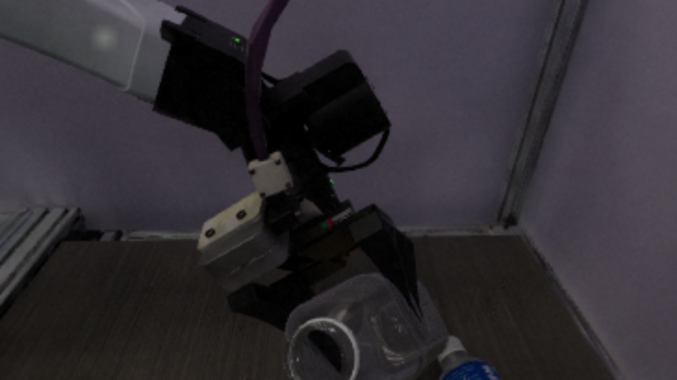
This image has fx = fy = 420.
**Question:** Which has the larger depth value, the clear bottle located at (x=397, y=340) or the spot at (x=433, y=117)? Format: JSON
**Answer:** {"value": "spot at (x=433, y=117)"}

**Question:** Which has the larger depth value, the spot at (x=240, y=26) or the spot at (x=644, y=362)? Format: JSON
**Answer:** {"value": "spot at (x=240, y=26)"}

**Question:** Which has the larger depth value, the spot at (x=492, y=45) or the spot at (x=401, y=156)? Format: JSON
**Answer:** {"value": "spot at (x=401, y=156)"}

**Question:** Which has the larger depth value, the spot at (x=384, y=82) or the spot at (x=138, y=225)? Format: JSON
**Answer:** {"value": "spot at (x=138, y=225)"}

